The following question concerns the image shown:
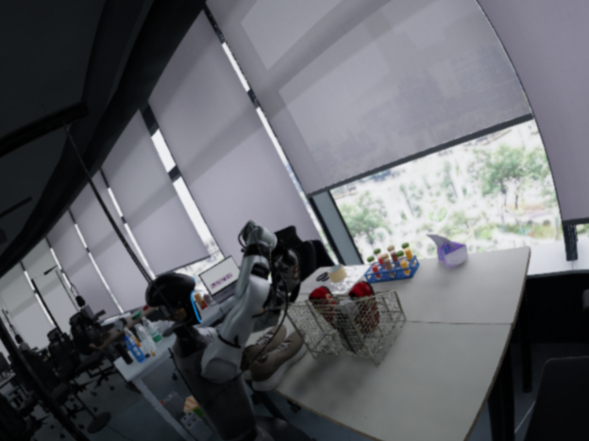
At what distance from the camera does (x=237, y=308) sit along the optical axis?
0.589 m

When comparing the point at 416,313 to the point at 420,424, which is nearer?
the point at 420,424

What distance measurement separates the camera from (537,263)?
109.2 cm

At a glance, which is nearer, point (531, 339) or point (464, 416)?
point (464, 416)

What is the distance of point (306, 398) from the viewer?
2.446 ft

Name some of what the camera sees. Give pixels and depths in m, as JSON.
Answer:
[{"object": "large grey brown shoe", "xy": [274, 368], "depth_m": 0.867}, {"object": "purple tissue pack", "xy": [452, 253], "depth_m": 0.994}, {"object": "blue tube rack", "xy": [413, 269], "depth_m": 1.146}]

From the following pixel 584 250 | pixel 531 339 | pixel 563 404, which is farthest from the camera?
pixel 531 339

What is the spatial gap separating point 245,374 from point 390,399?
535 millimetres

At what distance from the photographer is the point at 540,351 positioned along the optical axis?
3.532 ft

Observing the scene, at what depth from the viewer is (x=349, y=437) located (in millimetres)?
1279

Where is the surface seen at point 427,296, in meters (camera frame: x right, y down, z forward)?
(0.458, 0.263, 0.933)

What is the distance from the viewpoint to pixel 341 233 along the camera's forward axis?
7.015 ft

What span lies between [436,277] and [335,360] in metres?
0.485

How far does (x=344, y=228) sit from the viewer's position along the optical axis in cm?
216.3

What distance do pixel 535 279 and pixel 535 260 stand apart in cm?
11.8

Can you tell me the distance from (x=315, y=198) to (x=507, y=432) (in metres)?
1.788

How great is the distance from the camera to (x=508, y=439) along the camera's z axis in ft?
2.462

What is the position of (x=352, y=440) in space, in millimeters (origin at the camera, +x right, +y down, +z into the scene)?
(307, 1169, 1252)
